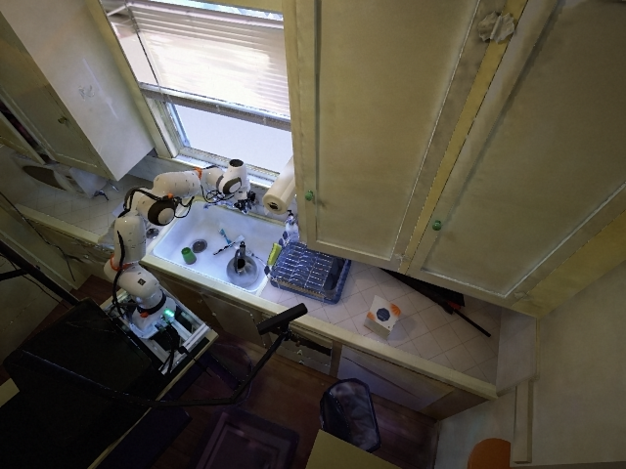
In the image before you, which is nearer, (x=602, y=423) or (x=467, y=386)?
(x=602, y=423)

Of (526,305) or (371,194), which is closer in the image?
(371,194)

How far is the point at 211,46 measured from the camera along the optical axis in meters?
1.27

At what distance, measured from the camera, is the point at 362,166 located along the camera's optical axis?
3.352 feet

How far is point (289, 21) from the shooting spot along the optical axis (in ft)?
2.54

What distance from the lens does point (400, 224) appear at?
3.863ft

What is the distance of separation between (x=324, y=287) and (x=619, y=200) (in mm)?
1108

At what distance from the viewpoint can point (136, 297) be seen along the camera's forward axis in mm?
1332

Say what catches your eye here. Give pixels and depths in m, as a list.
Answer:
- cabinet door [17, 82]: 1.417 m
- white box [382, 319]: 1.491 m
- dish rack [307, 268]: 1.736 m
- window blind [190, 43]: 1.296 m

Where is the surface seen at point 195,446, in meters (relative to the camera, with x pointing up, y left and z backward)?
(-1.376, 0.766, -2.105)

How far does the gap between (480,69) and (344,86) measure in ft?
1.02

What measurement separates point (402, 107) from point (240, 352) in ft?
7.14

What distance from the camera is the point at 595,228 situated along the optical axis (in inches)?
34.62

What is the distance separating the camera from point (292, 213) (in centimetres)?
191.5

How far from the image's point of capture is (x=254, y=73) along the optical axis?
1.29 meters

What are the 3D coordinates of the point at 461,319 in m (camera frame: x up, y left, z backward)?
(-0.427, -0.747, -1.633)

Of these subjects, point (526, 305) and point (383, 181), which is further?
point (526, 305)

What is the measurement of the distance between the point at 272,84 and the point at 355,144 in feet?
1.82
